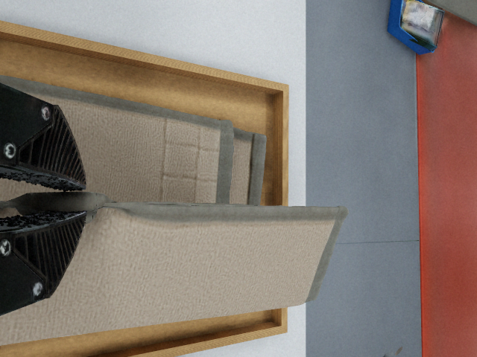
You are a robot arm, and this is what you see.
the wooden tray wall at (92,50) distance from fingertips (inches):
7
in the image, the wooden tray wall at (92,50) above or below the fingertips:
above
